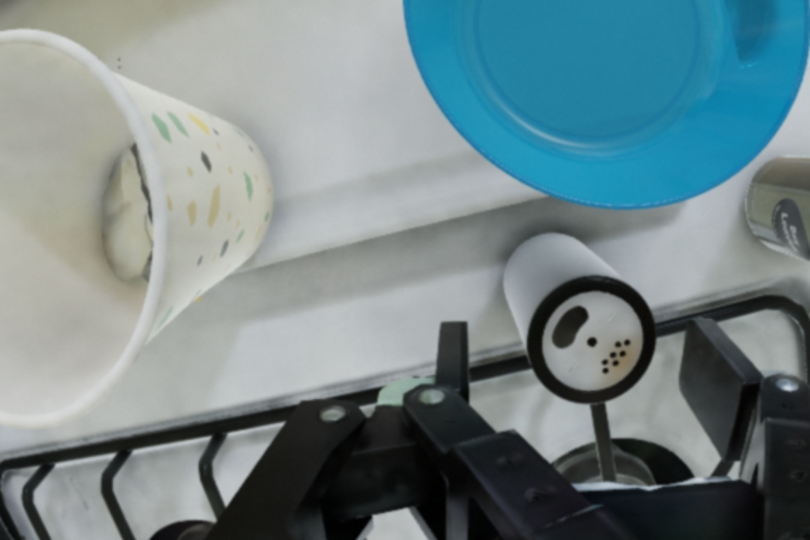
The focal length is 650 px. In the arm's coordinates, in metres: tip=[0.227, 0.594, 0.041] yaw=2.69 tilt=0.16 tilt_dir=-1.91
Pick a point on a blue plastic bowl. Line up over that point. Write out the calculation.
Blue plastic bowl: at (651, 81)
Where the gripper would land: (568, 333)
Offset right in the picture ≈ 0.035 m
Offset up in the picture ≈ 0.078 m
Picture right, in the arm's axes = (cos(yaw), sin(yaw)) = (cos(2.69), sin(2.69)) = (-0.900, 0.436)
Picture up, in the arm's axes = (-sin(yaw), cos(yaw)) = (-0.436, -0.900)
Move = offset right · picture right + offset up · picture up = 0.035 · (-0.900, 0.436) + 0.078 · (-0.436, -0.900) = (-0.066, -0.055) m
Goal = tip + move = (0.227, 0.594) + (-0.066, -0.055) = (0.161, 0.539) m
Distance to move = √((-0.066)² + (-0.055)²) = 0.086 m
Lined up to begin with (within 0.02 m)? 0.086 ≥ 0.02, so no
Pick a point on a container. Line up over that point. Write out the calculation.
Container: at (564, 326)
Where the gripper would land: (568, 333)
Offset right in the picture ≈ -0.001 m
Offset up in the picture ≈ 0.003 m
Picture right, in the arm's axes = (cos(yaw), sin(yaw)) = (cos(2.69), sin(2.69)) = (-0.900, 0.436)
Picture up, in the arm's axes = (-sin(yaw), cos(yaw)) = (-0.436, -0.900)
Move = offset right · picture right + offset up · picture up = -0.001 · (-0.900, 0.436) + 0.003 · (-0.436, -0.900) = (0.000, -0.003) m
Goal = tip + move = (0.227, 0.594) + (0.000, -0.003) = (0.227, 0.591) m
Distance to move = √(0.000² + (-0.003)²) = 0.003 m
Lined up to begin with (within 0.02 m)? 0.003 < 0.02, so yes
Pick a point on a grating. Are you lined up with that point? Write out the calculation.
Grating: at (247, 422)
Where the gripper would land: (568, 333)
Offset right in the picture ≈ -0.131 m
Offset up in the picture ≈ -0.067 m
Picture right, in the arm's axes = (cos(yaw), sin(yaw)) = (cos(2.69), sin(2.69)) = (-0.900, 0.436)
Picture up, in the arm's axes = (-sin(yaw), cos(yaw)) = (-0.436, -0.900)
Move = offset right · picture right + offset up · picture up = -0.131 · (-0.900, 0.436) + (-0.067) · (-0.436, -0.900) = (0.147, 0.003) m
Goal = tip + move = (0.227, 0.594) + (0.147, 0.003) = (0.374, 0.597) m
Distance to move = √(0.147² + 0.003²) = 0.147 m
Lined up (within 0.02 m)? 0.147 ≥ 0.02, so no
